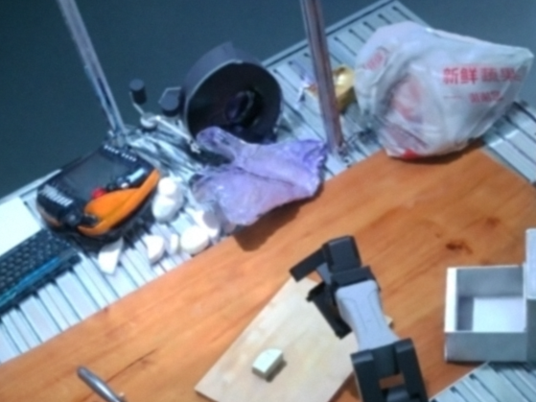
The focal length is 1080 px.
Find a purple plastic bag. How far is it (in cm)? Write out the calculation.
Location: (252, 182)
Edge pixels: (249, 225), (259, 143)
Span in pixels = sqrt((259 - 249)^2 + (225 - 143)^2) = 83 px
Real span ≈ 17.6 cm
Distance from the camera = focal length * real span / span in pixels = 1080 * 17.6 / 83 = 229.0 cm
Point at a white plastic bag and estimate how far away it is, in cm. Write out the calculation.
Location: (420, 81)
Edge pixels: (353, 77), (504, 113)
Span in pixels = sqrt((504 - 353)^2 + (113 - 77)^2) = 155 px
Real span ≈ 34.7 cm
Distance from the camera = focal length * real span / span in pixels = 1080 * 34.7 / 155 = 241.8 cm
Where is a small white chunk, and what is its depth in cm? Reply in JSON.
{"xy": [206, 218], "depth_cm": 230.4}
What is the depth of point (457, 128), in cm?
231.7
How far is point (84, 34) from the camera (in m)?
2.26
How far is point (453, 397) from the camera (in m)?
1.99
